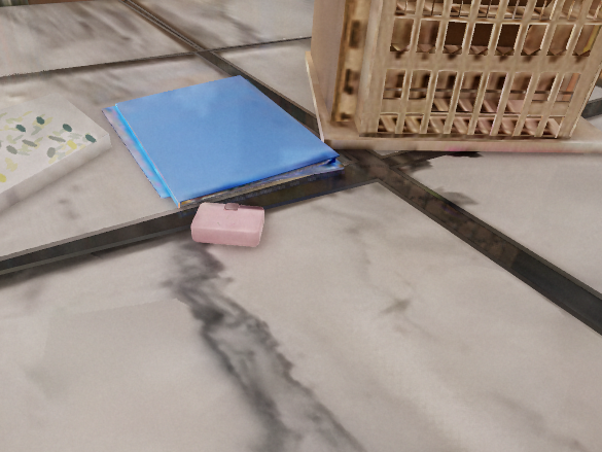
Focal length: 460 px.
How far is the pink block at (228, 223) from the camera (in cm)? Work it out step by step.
Real size ≈ 7.0 cm
Opposite edges: (192, 220), (263, 226)
Size in pixels = sqrt((263 - 192)^2 + (226 - 220)^2) = 71 px
Distance from the camera = focal length * real size / size in pixels = 460 * 7.0 / 71 = 45.4 cm
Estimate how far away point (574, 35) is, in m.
0.547
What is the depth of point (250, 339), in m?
0.365
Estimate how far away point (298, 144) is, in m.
0.605
